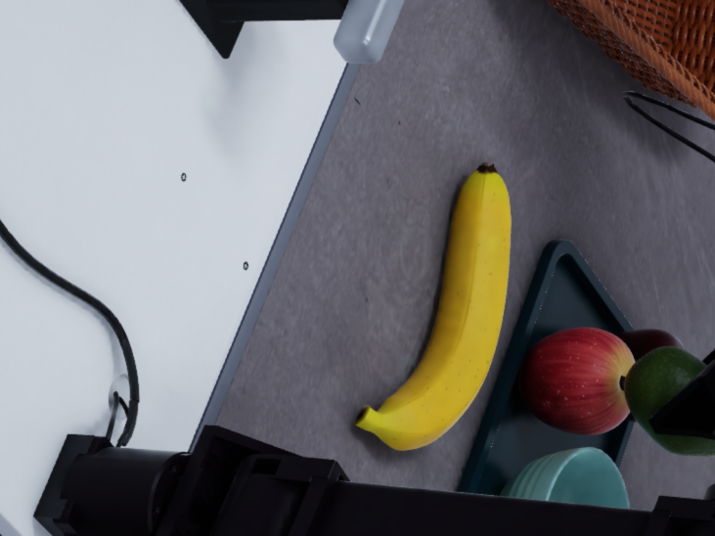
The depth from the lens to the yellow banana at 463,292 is 2.1 metres.
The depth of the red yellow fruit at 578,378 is 2.2 metres.
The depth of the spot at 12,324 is 1.8 metres.
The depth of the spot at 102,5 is 1.9 metres.
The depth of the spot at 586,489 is 2.2 metres.
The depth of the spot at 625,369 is 2.2 metres.
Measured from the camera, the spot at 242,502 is 1.8 metres away.
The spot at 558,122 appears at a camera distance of 2.3 metres.
